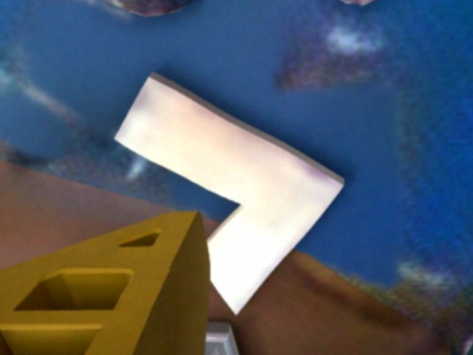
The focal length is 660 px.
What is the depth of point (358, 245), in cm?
25.4
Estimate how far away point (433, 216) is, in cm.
24.5
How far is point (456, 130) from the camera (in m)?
0.226
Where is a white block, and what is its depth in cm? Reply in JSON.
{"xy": [265, 173], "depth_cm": 23.0}
